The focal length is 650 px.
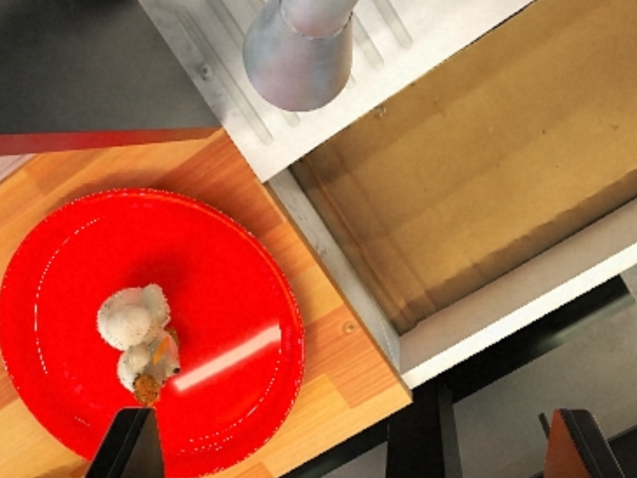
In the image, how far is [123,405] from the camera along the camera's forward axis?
0.410 metres

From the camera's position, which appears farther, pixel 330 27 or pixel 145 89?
pixel 145 89

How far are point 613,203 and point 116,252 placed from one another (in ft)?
1.065

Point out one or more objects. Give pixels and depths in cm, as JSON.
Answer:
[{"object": "white plush animal", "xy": [142, 327], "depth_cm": 33.9}]

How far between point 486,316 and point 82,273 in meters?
0.249

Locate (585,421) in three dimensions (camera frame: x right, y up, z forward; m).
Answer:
(0.054, -0.037, 0.126)

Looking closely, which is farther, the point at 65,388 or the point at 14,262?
the point at 65,388

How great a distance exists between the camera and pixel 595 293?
2.913 ft

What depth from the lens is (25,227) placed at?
39.5 cm

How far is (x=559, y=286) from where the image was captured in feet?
1.237

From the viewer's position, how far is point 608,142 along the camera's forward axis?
42.5 cm

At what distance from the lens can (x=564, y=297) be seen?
37.8 centimetres

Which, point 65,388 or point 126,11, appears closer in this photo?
point 126,11

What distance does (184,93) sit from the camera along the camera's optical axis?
337 mm

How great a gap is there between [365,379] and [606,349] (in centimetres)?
68.4

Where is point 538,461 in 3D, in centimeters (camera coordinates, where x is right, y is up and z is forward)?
(35.1, -35.5, 99.3)

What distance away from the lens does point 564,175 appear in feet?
1.421

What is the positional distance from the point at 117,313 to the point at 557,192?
293mm
